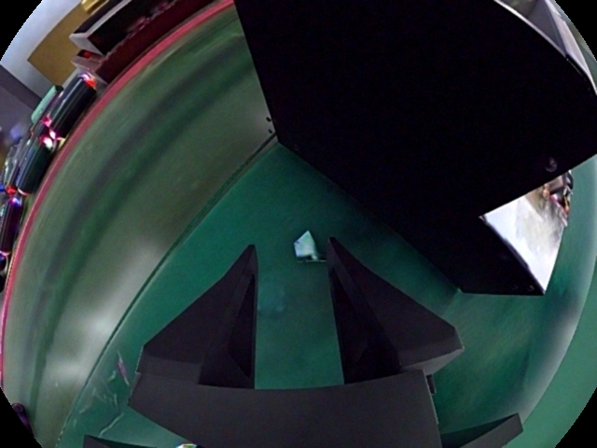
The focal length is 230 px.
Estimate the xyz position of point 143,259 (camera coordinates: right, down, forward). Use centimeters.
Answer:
(-13.8, 3.2, 17.5)

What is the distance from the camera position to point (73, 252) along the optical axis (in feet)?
0.61

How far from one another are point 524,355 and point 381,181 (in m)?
0.22

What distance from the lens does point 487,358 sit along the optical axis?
128 millimetres

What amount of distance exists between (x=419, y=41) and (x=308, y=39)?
0.136ft

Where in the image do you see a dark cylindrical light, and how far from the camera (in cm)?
(46, 142), 21.6 cm

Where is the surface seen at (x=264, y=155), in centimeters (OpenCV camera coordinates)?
(-2.8, -5.6, 18.4)

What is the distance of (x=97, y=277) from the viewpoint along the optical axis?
17.7cm

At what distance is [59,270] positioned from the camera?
0.607 ft

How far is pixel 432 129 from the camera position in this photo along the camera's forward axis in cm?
6.3

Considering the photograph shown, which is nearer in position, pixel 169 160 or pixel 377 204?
pixel 377 204

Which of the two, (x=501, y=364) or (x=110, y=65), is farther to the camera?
(x=110, y=65)

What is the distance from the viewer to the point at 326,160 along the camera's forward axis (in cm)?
14.4

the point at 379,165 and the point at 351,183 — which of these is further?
the point at 351,183

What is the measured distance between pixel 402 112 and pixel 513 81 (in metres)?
0.04

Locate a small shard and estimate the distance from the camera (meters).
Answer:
(310,249), 0.159 meters

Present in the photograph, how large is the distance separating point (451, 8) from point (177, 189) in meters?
0.21

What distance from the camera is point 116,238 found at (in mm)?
183

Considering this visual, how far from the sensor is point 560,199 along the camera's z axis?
70mm
